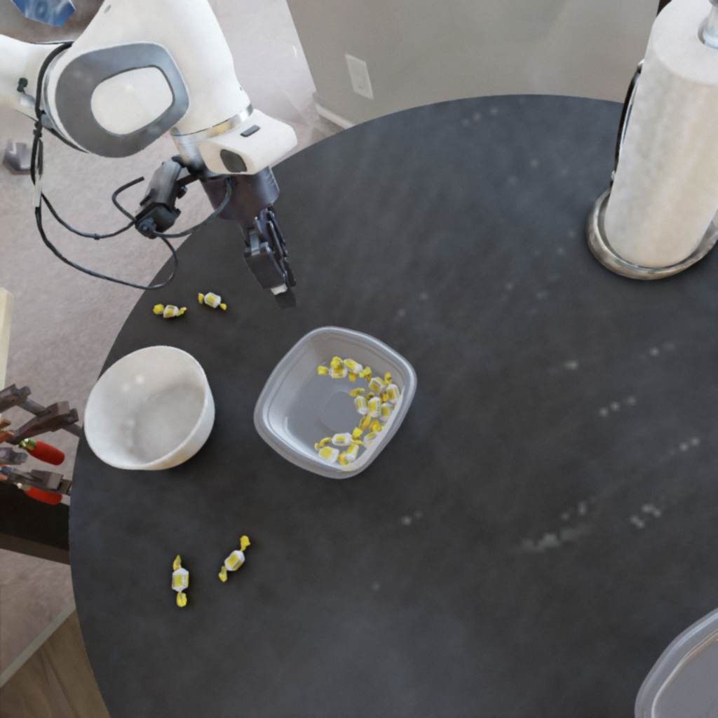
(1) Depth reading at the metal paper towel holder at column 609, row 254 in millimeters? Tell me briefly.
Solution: Looks like 781 mm.
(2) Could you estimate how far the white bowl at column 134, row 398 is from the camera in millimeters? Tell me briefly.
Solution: 829 mm.
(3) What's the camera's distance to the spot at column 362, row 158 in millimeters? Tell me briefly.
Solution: Roughly 965 mm from the viewpoint.
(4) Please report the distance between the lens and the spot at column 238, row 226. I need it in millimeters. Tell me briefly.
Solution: Estimated at 957 mm.
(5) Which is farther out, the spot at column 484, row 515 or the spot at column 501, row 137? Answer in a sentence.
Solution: The spot at column 501, row 137 is further.
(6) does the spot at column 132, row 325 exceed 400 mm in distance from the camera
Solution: yes
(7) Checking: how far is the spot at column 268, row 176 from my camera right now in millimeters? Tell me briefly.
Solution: About 663 mm from the camera.
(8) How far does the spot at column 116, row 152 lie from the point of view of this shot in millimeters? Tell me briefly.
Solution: Approximately 561 mm.
